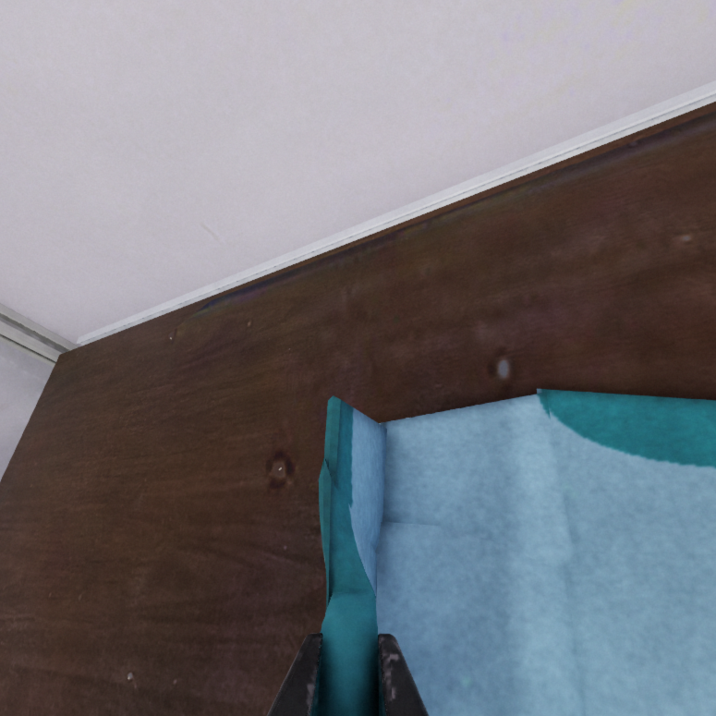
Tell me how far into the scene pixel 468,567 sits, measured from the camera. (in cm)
Depth: 15 cm.
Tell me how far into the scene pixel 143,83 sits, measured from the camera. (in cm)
Depth: 30 cm.
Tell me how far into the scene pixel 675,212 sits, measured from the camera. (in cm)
Depth: 22 cm.
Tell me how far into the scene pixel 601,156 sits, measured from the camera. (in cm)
Depth: 26 cm.
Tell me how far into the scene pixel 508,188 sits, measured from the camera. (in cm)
Depth: 28 cm.
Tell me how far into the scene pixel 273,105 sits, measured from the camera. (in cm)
Depth: 30 cm.
